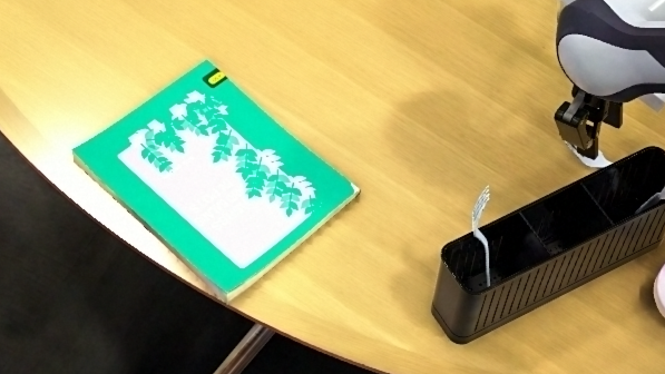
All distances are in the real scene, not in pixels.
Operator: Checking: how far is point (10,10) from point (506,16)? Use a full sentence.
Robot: From point (10,10) to point (506,16) it is 0.55 m.
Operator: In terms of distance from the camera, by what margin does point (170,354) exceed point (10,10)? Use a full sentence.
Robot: The depth gap between point (10,10) and the farther point (170,354) is 0.39 m.
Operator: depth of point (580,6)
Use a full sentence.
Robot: The estimated depth of point (580,6) from the camera is 1.69 m.
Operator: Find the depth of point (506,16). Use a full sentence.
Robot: The depth of point (506,16) is 2.14 m.
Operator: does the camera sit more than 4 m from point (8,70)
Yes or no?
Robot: no
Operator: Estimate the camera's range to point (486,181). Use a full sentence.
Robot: Point (486,181) is at a depth of 2.02 m.
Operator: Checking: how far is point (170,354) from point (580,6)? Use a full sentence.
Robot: The 3D distance between point (170,354) and point (580,6) comes to 0.99 m.
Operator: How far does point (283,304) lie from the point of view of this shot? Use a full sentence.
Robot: Relative to the camera, point (283,304) sits at a depth of 1.93 m.
